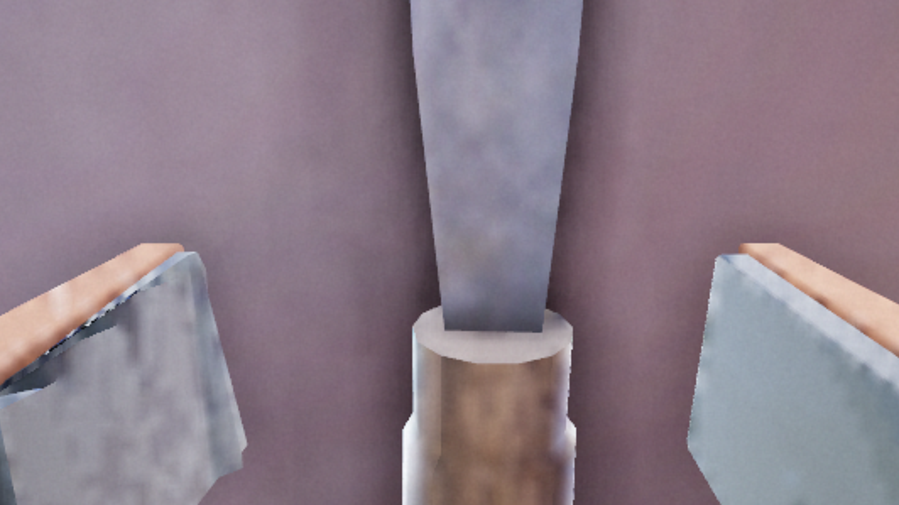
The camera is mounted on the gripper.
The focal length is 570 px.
How far does pixel 453,36 sit to either side of the jaws? Use a full sentence.
=> The side offset from the fingertips to pixel 453,36 works out to 0.1 cm to the left.
Find the depth of pixel 453,36. Use a full sentence.
=> Pixel 453,36 sits 6.6 cm from the camera.
Please report the up or down distance, in the wrist camera image, between the gripper's pointing line and pixel 453,36. Use a full sentence.
=> The gripper's vertical error to pixel 453,36, expressed in its own frame, is 3.5 cm up.
Quick one: gripper-relative move to pixel 490,24, all three components? Use a full sentence.
=> The displacement from the fingertips to pixel 490,24 in the end-effector frame is 0.3 cm to the right, 3.6 cm up and 1.3 cm forward.
I want to know how far pixel 490,313 is from the camera. Use a full sentence.
=> The depth of pixel 490,313 is 7.6 cm.
How far do I shift left or right to line up with pixel 490,313? Use a full sentence.
=> For the fingers to line up with pixel 490,313, the hand should shift 0.3 cm to the right.
